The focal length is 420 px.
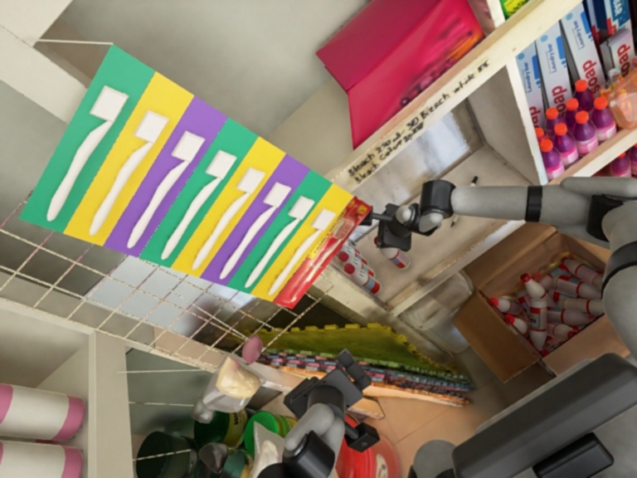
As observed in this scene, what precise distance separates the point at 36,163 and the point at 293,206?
0.519m

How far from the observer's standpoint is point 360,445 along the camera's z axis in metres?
0.664

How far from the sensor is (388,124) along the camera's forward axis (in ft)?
2.249

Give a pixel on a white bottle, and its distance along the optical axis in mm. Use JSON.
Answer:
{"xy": [535, 324], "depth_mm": 1116}

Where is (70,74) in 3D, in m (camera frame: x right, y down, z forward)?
(-0.279, -0.186, 0.474)

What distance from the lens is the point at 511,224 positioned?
3.254 ft

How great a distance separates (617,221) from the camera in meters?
0.583

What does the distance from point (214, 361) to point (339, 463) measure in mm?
549

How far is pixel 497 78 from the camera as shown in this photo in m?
0.768

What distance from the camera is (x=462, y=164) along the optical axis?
1158mm

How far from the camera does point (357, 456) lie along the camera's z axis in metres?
1.164

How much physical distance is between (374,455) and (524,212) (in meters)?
0.865

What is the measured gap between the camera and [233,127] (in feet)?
1.761

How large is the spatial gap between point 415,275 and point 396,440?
26.01 inches

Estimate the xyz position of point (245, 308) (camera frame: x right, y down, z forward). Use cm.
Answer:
(-22.0, 20.8, 126.2)

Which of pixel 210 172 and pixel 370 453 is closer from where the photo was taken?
pixel 210 172

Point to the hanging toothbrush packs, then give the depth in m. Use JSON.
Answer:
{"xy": [251, 220], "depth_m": 0.626}

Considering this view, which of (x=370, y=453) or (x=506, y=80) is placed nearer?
(x=506, y=80)

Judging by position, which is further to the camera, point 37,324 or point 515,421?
point 37,324
